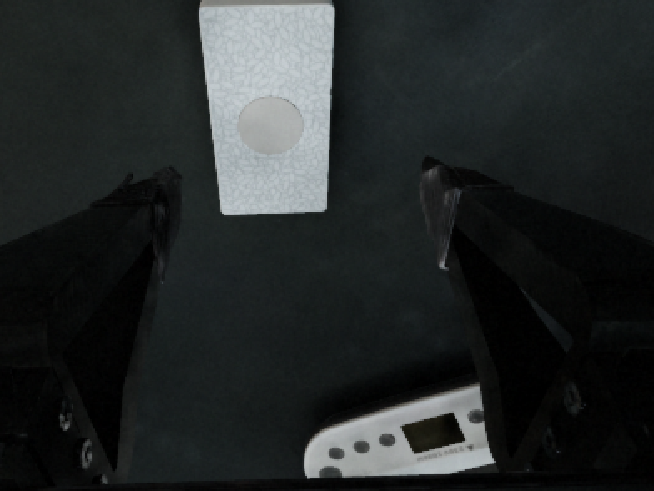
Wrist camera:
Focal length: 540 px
From this vantage point, how far off is the spot at pixel (543,453)?
Roughly 98 millimeters.
Is the spot at pixel (2,166) less than 100 millimeters away from where the picture was taken?
No.
What is the Euclidean distance between the spot at pixel (543,284) and the spot at pixel (407,289)?
Roughly 161 millimeters.
How do the spot at pixel (543,284) and the spot at pixel (264,10) compare, which is closer to the camera?
The spot at pixel (543,284).
Could you tell me how far apart the spot at pixel (2,166) and the spot at pixel (264,10) really are?
Roughly 116 millimeters.
How far away from the viewer does the spot at pixel (407,289) sit?
Roughly 251 millimeters.
